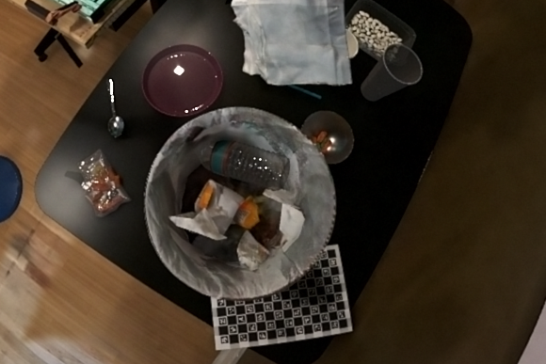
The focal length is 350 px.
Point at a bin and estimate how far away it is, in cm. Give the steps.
Pixel: (317, 174)
Edges: (196, 290), (282, 118)
Apparent size = sqrt((282 - 196)^2 + (290 - 118)^2) = 192 px
Actual size: about 27.9 cm
Depth = focal length * actual size / apparent size = 350 * 27.9 / 192 = 50.9 cm
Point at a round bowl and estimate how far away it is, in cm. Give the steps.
Pixel: (342, 148)
Edges: (314, 112), (347, 156)
Apparent size = sqrt((347 - 314)^2 + (156 - 112)^2) = 55 px
Actual size: about 12.1 cm
Depth = focal length * actual size / apparent size = 350 * 12.1 / 55 = 77.0 cm
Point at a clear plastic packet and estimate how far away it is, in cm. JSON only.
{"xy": [108, 196], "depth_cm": 73.5}
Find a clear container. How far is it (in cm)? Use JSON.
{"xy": [399, 31], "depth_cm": 77.5}
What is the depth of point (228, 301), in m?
0.72
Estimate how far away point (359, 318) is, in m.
0.71
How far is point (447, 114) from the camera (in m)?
0.82
